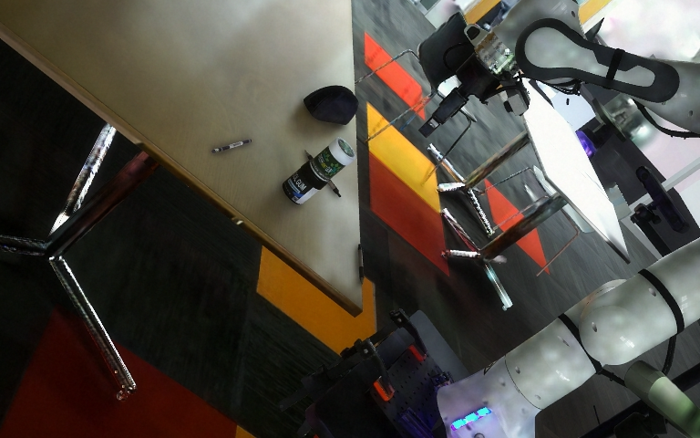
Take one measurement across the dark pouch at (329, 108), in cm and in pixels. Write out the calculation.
Physical span ≈ 9.7 cm
Opposite edges: (327, 122), (334, 85)
Span in pixels = sqrt((334 - 327)^2 + (122 - 85)^2) = 38 px
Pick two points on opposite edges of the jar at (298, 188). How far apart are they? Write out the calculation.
Physical span ≈ 6.2 cm
Opposite edges: (289, 177), (307, 199)
Span in pixels = sqrt((307 - 289)^2 + (199 - 177)^2) = 28 px
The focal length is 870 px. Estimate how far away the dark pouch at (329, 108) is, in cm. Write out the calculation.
Distance from the camera = focal length * physical span / span in pixels = 870 * 9.7 / 38 = 222.1 cm
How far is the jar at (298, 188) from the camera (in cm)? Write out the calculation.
Distance from the camera = focal length * physical span / span in pixels = 870 * 6.2 / 28 = 192.6 cm
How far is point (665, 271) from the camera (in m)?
1.35
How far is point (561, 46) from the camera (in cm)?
138.5
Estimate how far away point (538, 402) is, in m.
1.45
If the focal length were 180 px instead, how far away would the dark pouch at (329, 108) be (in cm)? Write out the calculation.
Distance from the camera = focal length * physical span / span in pixels = 180 * 9.7 / 38 = 45.9 cm
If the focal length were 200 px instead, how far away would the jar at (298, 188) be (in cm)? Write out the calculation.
Distance from the camera = focal length * physical span / span in pixels = 200 * 6.2 / 28 = 44.3 cm
